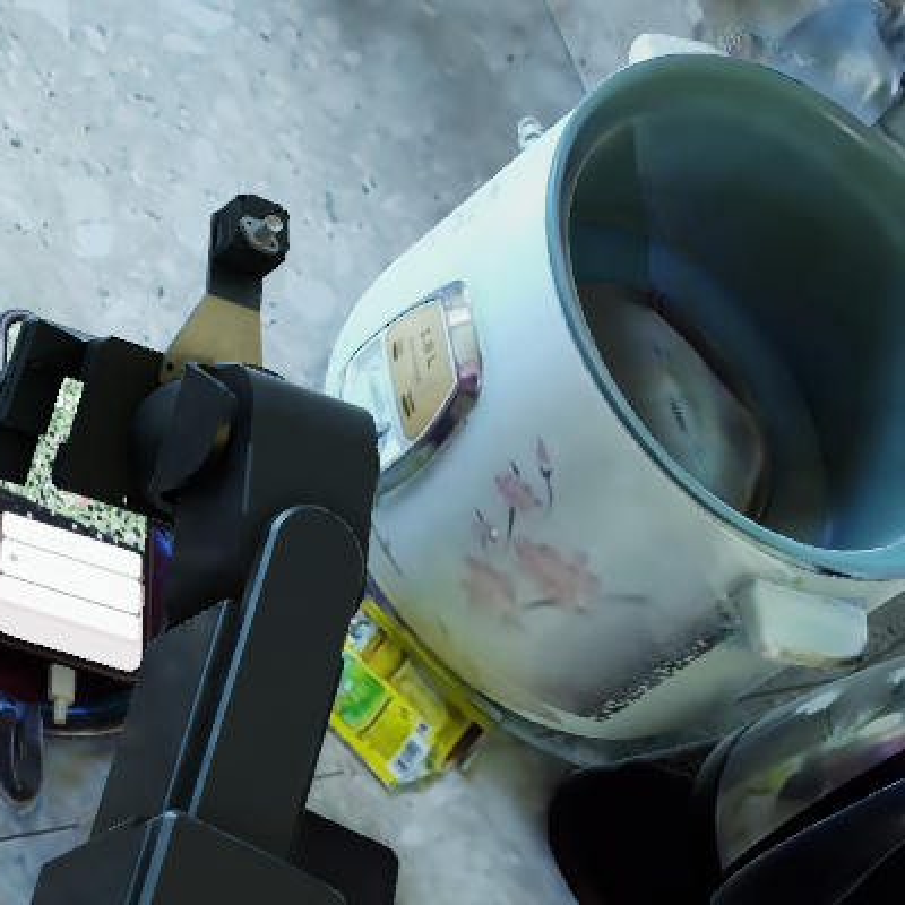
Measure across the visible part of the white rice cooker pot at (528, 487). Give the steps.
Actual size ≈ 24.7 cm
Edge pixels: (407, 250), (726, 705)
Apparent size = sqrt((726 - 407)^2 + (705 - 250)^2) = 556 px
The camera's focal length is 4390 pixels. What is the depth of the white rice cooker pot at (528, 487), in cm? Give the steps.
Depth = focal length * actual size / apparent size = 4390 * 24.7 / 556 = 195.0 cm
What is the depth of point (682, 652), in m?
1.906
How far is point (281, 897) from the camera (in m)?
1.588
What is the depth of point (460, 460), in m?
1.894
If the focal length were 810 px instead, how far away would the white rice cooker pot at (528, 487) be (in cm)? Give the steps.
Depth = focal length * actual size / apparent size = 810 * 24.7 / 556 = 36.0 cm
